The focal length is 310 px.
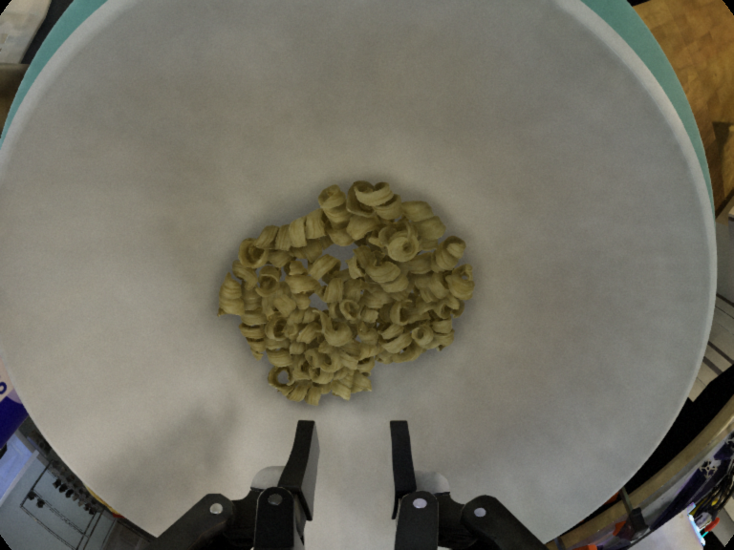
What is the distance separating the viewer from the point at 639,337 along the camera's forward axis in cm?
8.6

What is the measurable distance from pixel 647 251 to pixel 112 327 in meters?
0.225

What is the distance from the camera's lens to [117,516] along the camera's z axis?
30.6 centimetres

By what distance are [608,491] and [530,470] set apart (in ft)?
0.176

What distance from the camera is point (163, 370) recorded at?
0.516 ft

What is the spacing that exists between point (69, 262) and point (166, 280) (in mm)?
67

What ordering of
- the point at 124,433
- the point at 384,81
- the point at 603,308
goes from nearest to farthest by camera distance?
the point at 384,81
the point at 603,308
the point at 124,433

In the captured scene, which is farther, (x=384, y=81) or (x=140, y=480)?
(x=140, y=480)

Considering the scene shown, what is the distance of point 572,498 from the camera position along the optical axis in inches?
4.30

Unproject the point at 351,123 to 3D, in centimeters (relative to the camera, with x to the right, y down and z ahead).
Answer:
(-0.6, -5.6, 10.6)

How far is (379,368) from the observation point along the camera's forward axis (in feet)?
0.800

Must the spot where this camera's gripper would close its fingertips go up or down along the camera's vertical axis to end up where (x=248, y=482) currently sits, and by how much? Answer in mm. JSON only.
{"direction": "down", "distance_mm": 78}

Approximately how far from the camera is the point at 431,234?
168 millimetres

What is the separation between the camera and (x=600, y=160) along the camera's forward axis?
0.062 m

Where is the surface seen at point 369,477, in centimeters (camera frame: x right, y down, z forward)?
(0.2, 15.4, 20.0)

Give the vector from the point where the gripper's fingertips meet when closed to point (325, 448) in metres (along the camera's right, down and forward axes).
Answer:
(-0.027, 0.066, 0.093)

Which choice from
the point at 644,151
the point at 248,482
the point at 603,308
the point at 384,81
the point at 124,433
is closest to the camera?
the point at 644,151

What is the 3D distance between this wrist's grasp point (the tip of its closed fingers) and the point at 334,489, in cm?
11.7

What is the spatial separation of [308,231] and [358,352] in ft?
0.298

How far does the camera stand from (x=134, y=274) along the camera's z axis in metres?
0.123

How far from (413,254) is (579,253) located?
0.280ft

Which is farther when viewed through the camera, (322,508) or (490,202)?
(322,508)

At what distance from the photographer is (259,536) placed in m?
0.063

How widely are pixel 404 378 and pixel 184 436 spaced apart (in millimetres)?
171

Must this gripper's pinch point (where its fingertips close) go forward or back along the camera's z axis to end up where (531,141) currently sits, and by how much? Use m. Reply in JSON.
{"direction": "back", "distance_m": 0.046}

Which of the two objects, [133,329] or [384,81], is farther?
[133,329]

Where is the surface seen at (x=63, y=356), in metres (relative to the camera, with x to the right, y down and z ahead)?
(-0.138, 0.037, 0.089)
